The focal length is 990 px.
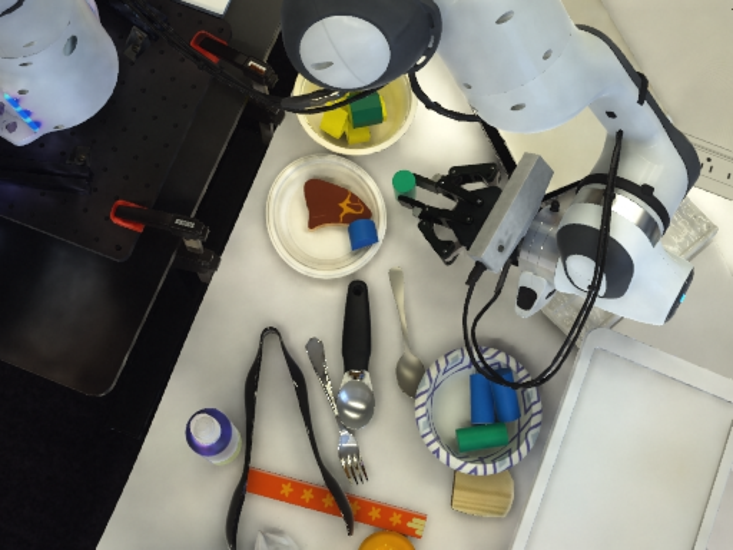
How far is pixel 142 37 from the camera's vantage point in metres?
1.11

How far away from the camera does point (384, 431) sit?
3.912ft

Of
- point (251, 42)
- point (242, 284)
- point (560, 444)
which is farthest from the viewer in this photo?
point (242, 284)

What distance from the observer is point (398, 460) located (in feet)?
3.89

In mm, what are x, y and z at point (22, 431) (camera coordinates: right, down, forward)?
(-662, 301, 1897)

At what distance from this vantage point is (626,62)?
0.92 meters

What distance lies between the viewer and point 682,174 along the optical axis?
3.283ft

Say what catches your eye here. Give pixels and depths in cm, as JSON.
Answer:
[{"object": "brown toy food", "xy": [331, 204], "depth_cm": 124.2}, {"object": "silver fork", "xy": [350, 441], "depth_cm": 118.2}, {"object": "green cylinder", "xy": [403, 176], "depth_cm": 119.8}, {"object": "white plate", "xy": [321, 258], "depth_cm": 124.0}, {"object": "orange strip", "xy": [282, 491], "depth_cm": 116.6}, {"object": "black handled utensil", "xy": [350, 410], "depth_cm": 119.0}]

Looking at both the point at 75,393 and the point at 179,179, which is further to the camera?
the point at 75,393

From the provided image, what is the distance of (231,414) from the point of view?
46.83 inches

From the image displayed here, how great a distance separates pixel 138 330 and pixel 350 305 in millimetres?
268

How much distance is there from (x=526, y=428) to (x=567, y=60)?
0.51 metres

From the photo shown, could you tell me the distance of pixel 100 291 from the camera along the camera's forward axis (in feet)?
3.51

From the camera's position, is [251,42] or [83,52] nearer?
[83,52]

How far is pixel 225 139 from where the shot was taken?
1117mm

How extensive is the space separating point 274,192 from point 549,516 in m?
0.51

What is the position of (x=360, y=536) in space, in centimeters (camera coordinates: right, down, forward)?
(-0.8, 30.7, 116.1)

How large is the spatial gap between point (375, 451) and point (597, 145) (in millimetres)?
478
